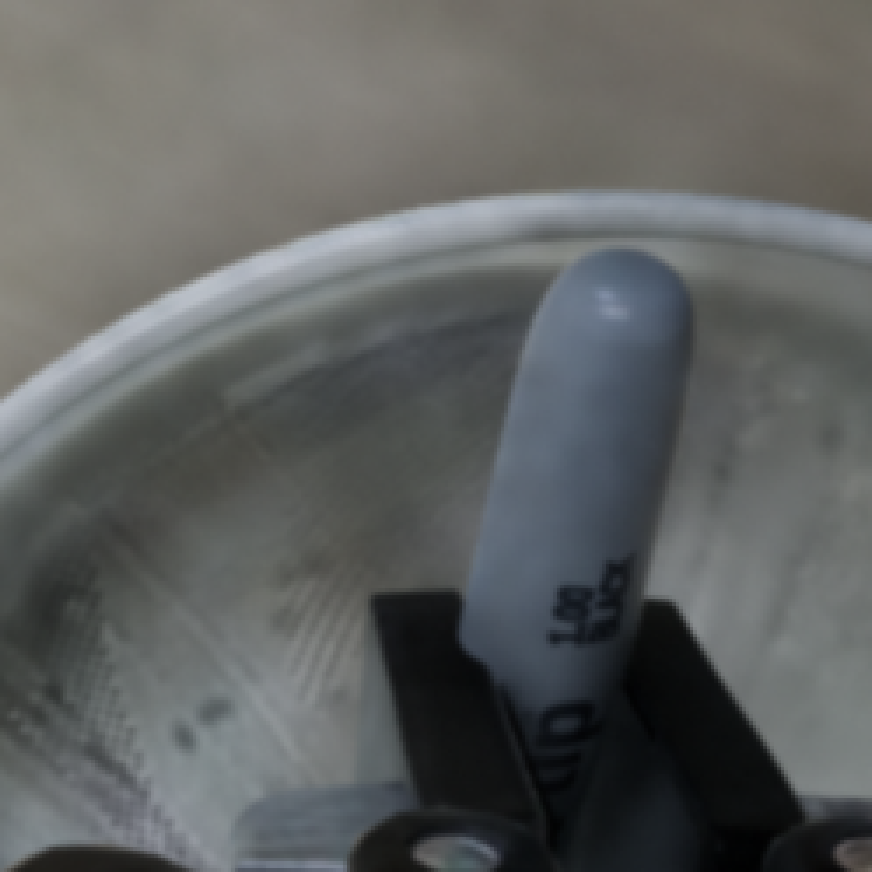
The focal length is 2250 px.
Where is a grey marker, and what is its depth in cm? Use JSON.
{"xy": [569, 635], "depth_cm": 14.6}
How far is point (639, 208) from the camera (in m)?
0.162
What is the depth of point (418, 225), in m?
0.163
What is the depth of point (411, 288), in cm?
19.2
